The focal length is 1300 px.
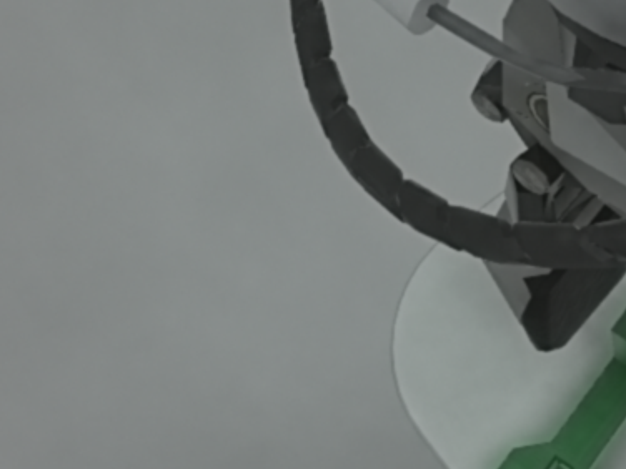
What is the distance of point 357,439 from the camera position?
1032mm

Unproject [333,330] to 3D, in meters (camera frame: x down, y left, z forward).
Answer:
(0.078, -0.017, 1.071)

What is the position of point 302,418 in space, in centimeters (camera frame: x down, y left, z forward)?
(14.7, 0.8, 105.0)

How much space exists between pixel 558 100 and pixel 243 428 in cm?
85.6

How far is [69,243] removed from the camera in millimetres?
1161

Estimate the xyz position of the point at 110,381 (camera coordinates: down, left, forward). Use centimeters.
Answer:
(12.2, 16.3, 110.4)

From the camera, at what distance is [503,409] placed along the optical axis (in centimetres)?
34.0

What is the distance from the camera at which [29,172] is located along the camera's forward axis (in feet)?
3.927

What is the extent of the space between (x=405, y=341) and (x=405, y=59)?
2.678ft

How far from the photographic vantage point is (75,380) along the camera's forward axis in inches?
43.78

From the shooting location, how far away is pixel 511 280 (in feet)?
0.958

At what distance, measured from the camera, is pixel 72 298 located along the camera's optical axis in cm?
114.1

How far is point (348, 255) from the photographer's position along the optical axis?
109.2cm

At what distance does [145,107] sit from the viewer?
119.3cm

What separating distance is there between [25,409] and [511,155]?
0.453 m
